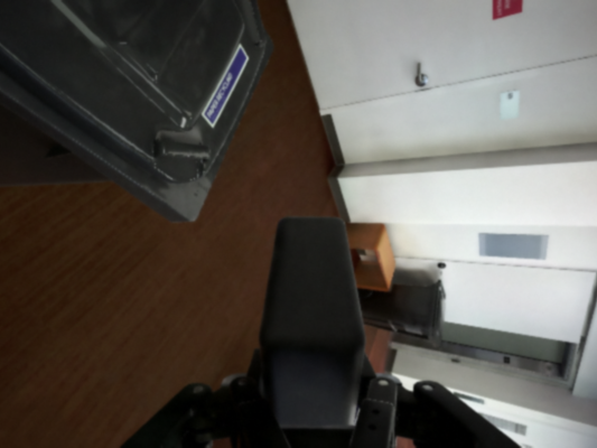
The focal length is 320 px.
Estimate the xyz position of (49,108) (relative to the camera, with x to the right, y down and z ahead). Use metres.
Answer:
(-0.298, -0.139, 0.386)

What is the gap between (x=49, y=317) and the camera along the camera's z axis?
123.2 cm

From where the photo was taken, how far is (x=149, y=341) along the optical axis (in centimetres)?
158.7

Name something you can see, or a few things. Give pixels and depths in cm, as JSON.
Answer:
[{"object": "dark rectangular box", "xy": [301, 307], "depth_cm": 15.7}]

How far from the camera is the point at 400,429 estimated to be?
14.2 cm

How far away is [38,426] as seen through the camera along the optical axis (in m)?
1.208

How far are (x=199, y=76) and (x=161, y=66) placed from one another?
73mm

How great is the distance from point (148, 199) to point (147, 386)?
1.438 metres

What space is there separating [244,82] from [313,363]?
590 mm

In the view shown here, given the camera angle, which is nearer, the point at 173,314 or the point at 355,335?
the point at 355,335

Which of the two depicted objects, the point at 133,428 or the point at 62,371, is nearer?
the point at 62,371

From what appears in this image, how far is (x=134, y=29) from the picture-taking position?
0.413 meters

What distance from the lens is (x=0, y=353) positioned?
1.111 m

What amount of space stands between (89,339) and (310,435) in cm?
157.4

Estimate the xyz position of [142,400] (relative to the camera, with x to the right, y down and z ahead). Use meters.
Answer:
(-0.754, 0.853, 1.563)

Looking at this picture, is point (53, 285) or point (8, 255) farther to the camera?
point (53, 285)

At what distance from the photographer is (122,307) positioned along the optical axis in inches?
57.89

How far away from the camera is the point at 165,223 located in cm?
164.9
